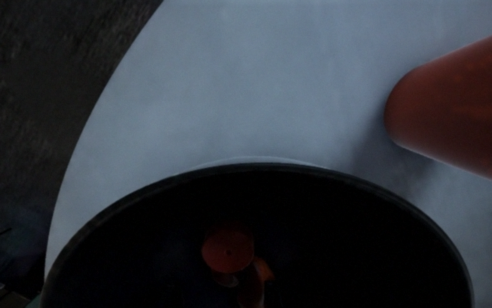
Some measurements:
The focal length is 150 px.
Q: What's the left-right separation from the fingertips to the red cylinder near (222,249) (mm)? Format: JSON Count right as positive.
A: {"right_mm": -4}
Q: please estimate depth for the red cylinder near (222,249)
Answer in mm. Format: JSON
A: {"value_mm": 111}
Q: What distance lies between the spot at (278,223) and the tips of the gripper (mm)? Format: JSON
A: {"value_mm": 55}
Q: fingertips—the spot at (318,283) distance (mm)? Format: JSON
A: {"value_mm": 84}
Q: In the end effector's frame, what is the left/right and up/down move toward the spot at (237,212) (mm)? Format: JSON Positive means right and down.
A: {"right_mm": 6, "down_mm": -19}
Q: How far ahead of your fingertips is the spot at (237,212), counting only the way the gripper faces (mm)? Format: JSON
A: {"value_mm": 37}
